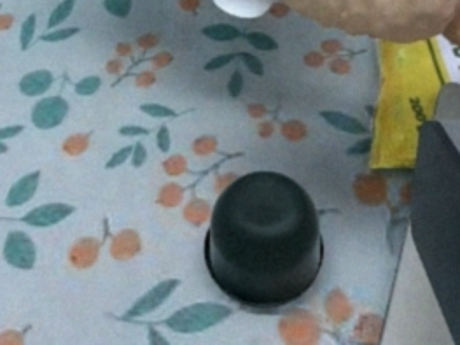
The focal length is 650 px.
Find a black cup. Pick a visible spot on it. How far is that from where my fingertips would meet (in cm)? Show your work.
Where the fingertips would meet: at (157, 154), depth ≈ 11.2 cm
Black cup: at (268, 218), depth ≈ 40.8 cm
Ahead = object depth - fingertip depth = 40.8 - 11.2 = 29.6 cm
Right of the fingertips ≈ 3.2 cm
Down from the fingertips ≈ 6.8 cm
Total distance = sqrt(ahead^2 + right^2 + down^2) = sqrt(29.6^2 + 3.2^2 + 6.8^2) = 30.5 cm
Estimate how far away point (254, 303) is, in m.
0.434
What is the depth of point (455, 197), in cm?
8.6
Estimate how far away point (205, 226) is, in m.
0.486
